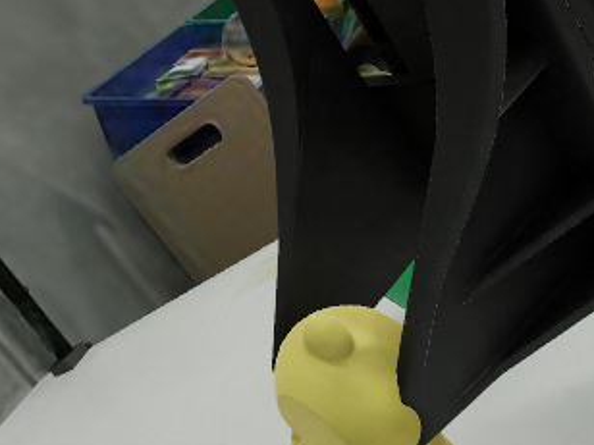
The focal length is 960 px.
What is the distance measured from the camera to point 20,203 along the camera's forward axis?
58.91 inches

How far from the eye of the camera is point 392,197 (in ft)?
0.965

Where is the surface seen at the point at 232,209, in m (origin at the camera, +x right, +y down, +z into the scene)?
(-0.098, -0.020, 1.437)

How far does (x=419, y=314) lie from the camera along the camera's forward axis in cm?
22.8

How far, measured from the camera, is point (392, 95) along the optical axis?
286 millimetres

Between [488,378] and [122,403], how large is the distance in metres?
0.670

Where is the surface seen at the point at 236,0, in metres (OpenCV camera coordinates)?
(-0.018, -0.063, 0.278)

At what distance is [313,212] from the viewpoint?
27.6cm

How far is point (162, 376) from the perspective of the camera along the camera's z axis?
85.6 centimetres

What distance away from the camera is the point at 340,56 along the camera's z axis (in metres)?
0.280

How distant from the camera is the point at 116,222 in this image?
166.3 centimetres

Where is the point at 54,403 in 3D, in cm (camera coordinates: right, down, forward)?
(-26.9, 20.2, 104.2)

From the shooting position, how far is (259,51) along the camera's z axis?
11.03 inches
